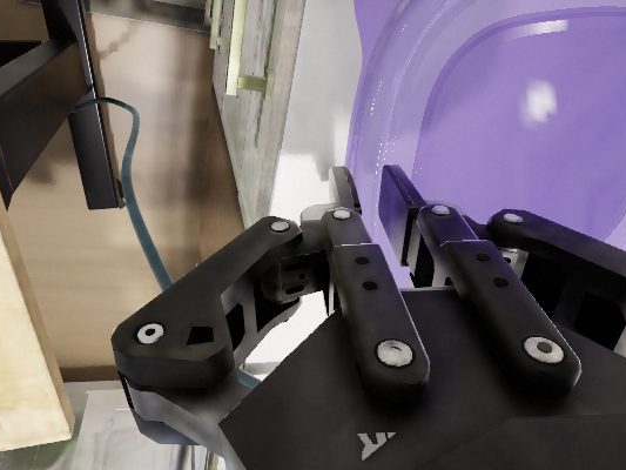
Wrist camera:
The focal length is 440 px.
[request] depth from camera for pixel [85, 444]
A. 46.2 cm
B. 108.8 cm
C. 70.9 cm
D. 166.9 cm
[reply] B.
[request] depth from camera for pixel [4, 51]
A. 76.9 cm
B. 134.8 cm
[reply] A.
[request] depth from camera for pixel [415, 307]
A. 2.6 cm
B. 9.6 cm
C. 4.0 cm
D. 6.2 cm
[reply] B.
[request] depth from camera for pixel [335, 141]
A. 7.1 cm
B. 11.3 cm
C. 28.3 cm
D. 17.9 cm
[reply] D.
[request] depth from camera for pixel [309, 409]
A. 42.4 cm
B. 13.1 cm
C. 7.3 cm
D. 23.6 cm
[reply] C.
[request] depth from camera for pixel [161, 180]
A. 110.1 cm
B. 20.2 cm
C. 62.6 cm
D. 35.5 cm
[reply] A.
